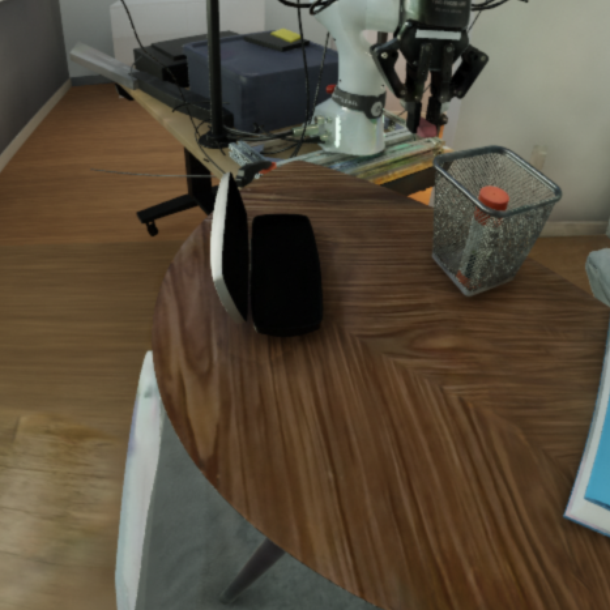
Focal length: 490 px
> Distance of the wire mesh container near (502, 273) from camera < 30 centimeters?
nope
> Is the glasses case near (277, 251) less than 100 centimeters from the camera?
yep
> How far does the camera sit from the spot at (400, 167)?
around 114 centimeters
> Does the spot at (499, 306) or the spot at (354, 17) sit farther from the camera?
the spot at (354, 17)
> How far away from the viewer does the spot at (274, 96) sit?
around 118 centimeters
